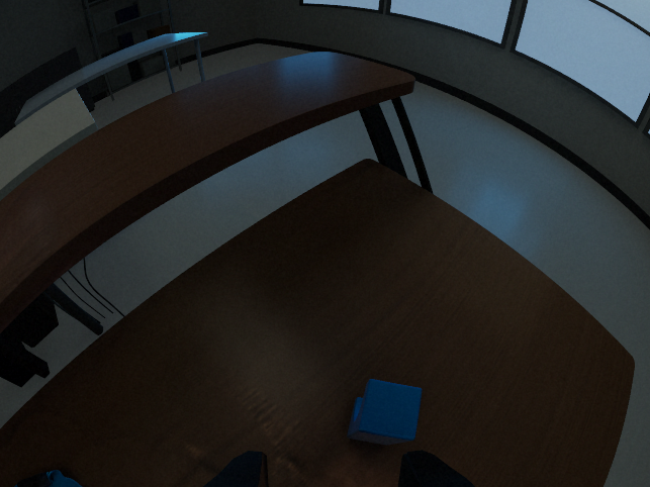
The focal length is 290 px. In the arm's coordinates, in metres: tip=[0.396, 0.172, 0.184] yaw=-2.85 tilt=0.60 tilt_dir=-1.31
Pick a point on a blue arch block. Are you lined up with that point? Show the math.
Blue arch block: pixel (374, 412)
Spot straight below the gripper: (325, 464)
Gap right in the picture ≈ 0.022 m
Gap up in the picture ≈ 0.029 m
Picture right, in the arm's axes = (cos(yaw), sin(yaw)) = (cos(-2.85), sin(-2.85)) = (-0.958, -0.287)
Picture up, in the arm's axes = (-sin(yaw), cos(yaw)) = (0.287, -0.958)
Move = gap right × picture right + gap up × picture up = 0.022 × (-0.958, -0.287) + 0.029 × (0.287, -0.958) = (-0.013, -0.034) m
Target = tip + move = (0.396, 0.172) + (-0.013, -0.034) = (0.383, 0.138) m
Length of the move = √((-0.013)² + (-0.034)²) = 0.036 m
Lined up (within 0.02 m)? 0.036 ≥ 0.02, so no
